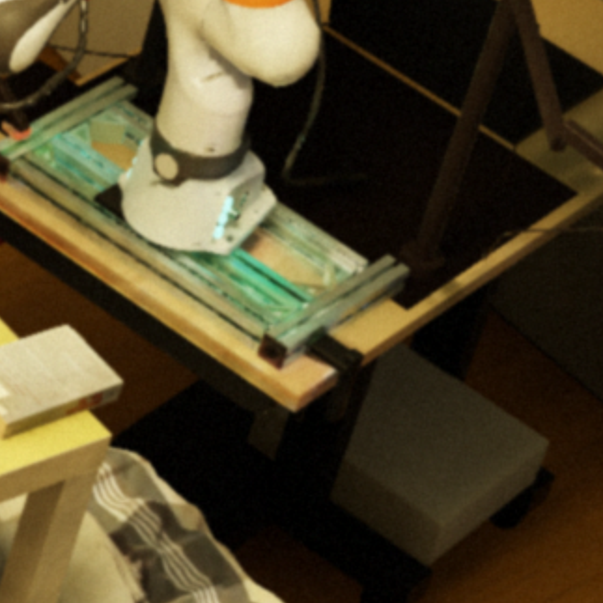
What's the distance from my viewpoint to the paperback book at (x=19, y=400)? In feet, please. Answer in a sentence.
Relative to the camera, the paperback book at (x=19, y=400) sits at a depth of 13.0 ft.
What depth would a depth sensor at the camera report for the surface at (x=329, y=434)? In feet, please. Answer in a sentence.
The surface at (x=329, y=434) lies at roughly 17.6 ft from the camera.
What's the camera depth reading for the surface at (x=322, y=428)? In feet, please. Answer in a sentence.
The estimated depth of the surface at (x=322, y=428) from the camera is 17.6 ft.
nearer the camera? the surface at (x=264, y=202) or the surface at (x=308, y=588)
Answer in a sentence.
Looking at the surface at (x=264, y=202) and the surface at (x=308, y=588), what sits nearer the lens is the surface at (x=264, y=202).
